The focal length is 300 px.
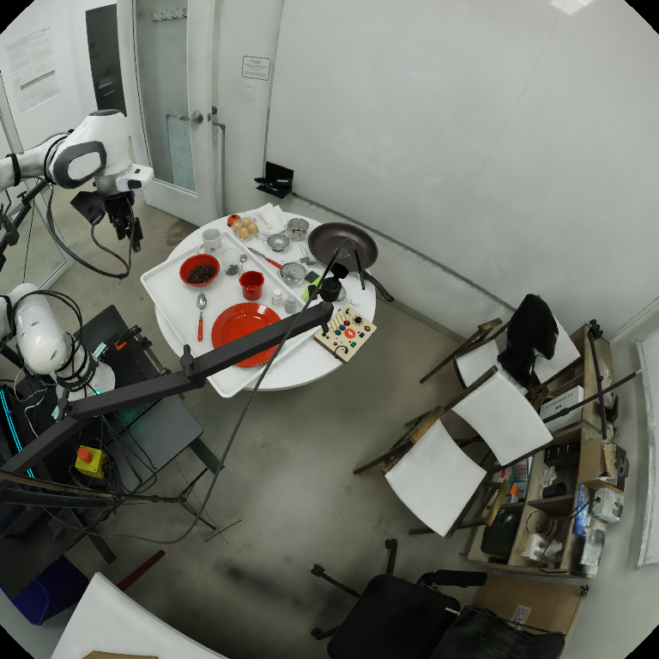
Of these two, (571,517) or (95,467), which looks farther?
(571,517)

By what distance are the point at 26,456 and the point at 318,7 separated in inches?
71.05

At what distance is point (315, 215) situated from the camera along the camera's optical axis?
188.2cm

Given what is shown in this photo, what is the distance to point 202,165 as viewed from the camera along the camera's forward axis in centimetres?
174.5

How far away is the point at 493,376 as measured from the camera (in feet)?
3.73

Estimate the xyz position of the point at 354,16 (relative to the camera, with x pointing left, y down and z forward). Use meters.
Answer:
(-0.112, -1.378, 0.831)

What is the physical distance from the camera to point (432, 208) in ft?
4.79

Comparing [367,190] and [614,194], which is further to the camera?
[367,190]

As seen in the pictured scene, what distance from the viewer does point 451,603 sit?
82.7 cm

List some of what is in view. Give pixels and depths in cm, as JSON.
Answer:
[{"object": "white cloth", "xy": [272, 215], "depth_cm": 135.5}, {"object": "office chair", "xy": [384, 619], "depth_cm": 78.3}, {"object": "wooden activity board", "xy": [358, 330], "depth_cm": 110.7}, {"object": "red bowl", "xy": [203, 259], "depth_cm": 113.7}]

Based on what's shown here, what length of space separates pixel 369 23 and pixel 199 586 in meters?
2.77

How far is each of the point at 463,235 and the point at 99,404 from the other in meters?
1.67

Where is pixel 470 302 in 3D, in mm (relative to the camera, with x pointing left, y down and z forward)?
(-902, -173, 1801)

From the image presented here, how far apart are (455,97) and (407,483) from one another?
5.556 feet

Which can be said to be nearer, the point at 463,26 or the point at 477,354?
the point at 463,26

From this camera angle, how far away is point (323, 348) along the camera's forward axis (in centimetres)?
107.5

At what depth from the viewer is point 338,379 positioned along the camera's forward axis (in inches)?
71.32

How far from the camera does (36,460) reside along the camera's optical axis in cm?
27.4
